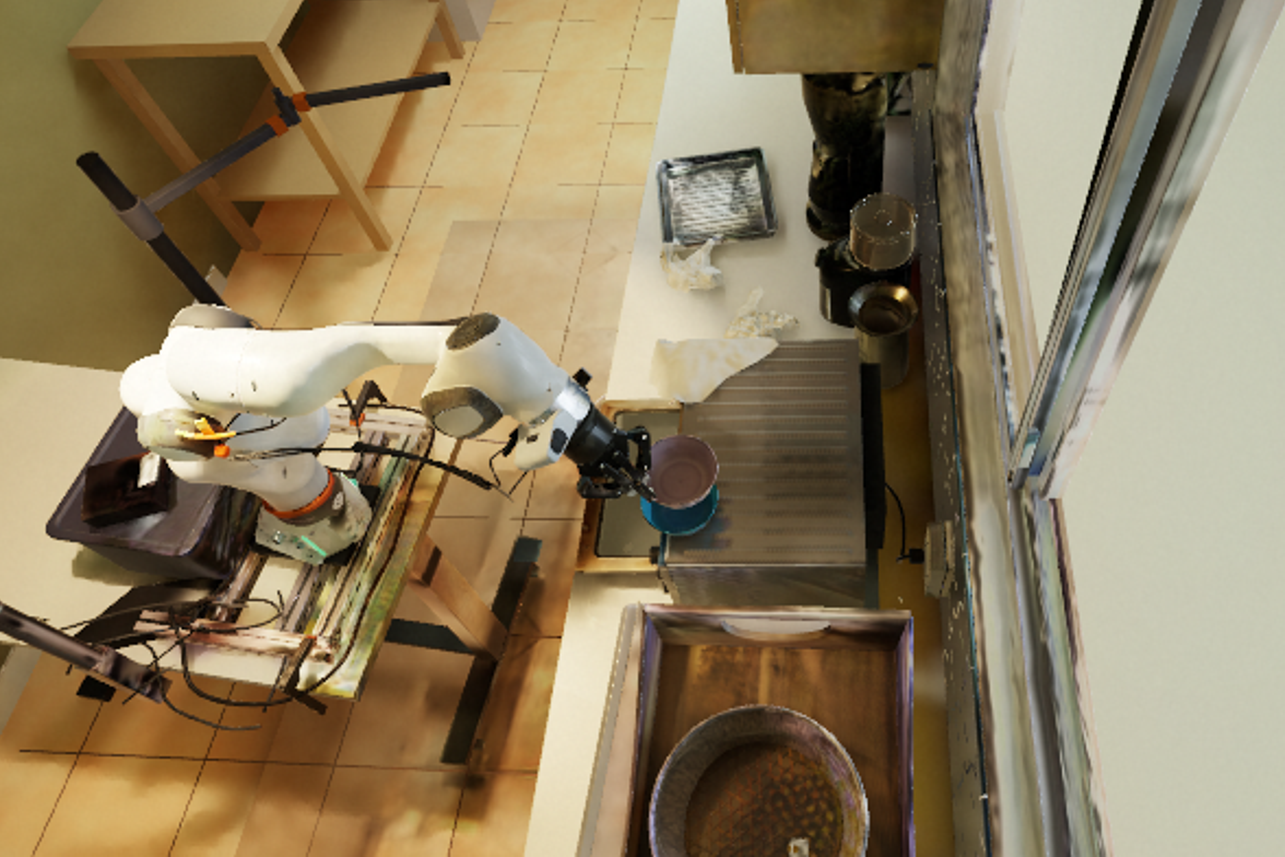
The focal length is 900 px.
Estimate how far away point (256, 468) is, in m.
1.533
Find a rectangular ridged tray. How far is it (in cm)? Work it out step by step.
Location: (698, 210)
Edges: (669, 206), (760, 193)
Apparent size = √((760 - 669)² + (206 - 193)²) = 92 px
Real size ≈ 21.3 cm
Depth = focal length × real size / apparent size = 900 × 21.3 / 92 = 208.4 cm
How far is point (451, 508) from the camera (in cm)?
275.4
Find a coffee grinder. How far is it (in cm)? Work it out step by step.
Location: (881, 221)
Edges: (815, 256), (910, 263)
Apparent size = √((910 - 815)² + (263 - 256)²) = 95 px
Real size ≈ 18.6 cm
Depth = focal length × real size / apparent size = 900 × 18.6 / 95 = 176.2 cm
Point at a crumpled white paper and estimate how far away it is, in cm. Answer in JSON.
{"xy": [678, 269], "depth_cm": 196.4}
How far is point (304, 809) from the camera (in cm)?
229.3
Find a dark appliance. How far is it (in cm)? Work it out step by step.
Location: (855, 169)
Edges: (813, 157), (882, 157)
Apparent size = 882 - 813 = 69 px
Real size ≈ 14.6 cm
Depth = focal length × real size / apparent size = 900 × 14.6 / 69 = 190.4 cm
